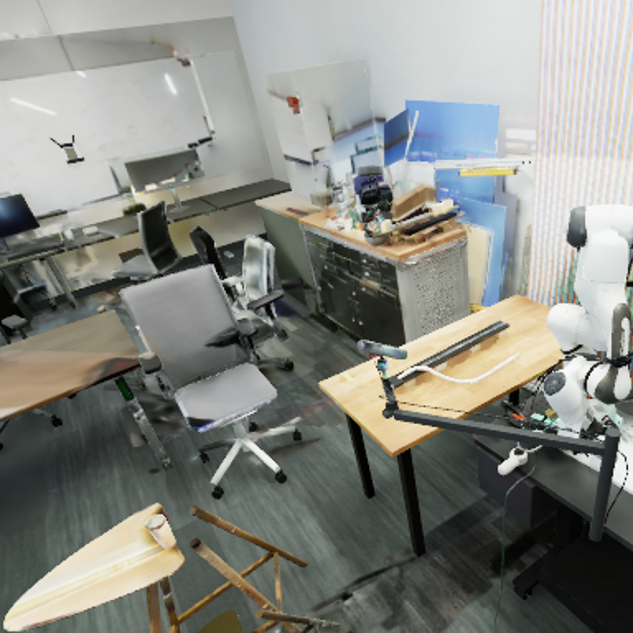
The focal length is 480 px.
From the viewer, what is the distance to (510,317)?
2.303 meters

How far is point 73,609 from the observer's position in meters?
1.356

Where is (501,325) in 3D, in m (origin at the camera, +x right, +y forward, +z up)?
(0.852, 2.134, -0.035)

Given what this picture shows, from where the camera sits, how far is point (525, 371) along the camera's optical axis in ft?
6.157

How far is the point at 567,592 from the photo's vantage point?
152.2 centimetres

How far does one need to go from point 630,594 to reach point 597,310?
1.144m

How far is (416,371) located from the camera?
1.955 metres

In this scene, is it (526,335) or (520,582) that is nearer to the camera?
(520,582)

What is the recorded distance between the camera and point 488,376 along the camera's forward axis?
74.91 inches

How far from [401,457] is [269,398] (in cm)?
97.9

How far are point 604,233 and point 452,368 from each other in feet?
3.176

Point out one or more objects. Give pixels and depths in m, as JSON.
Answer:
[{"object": "chair", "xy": [228, 406], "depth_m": 2.519}, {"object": "long black grooved rail", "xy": [485, 333], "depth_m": 2.102}]

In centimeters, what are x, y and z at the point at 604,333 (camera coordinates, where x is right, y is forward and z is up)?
(83.3, 129.5, -4.2)

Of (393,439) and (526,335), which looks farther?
(526,335)

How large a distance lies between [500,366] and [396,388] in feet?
1.473

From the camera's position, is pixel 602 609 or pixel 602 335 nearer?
pixel 602 335

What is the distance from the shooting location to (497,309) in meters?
2.407

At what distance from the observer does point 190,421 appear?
2470mm
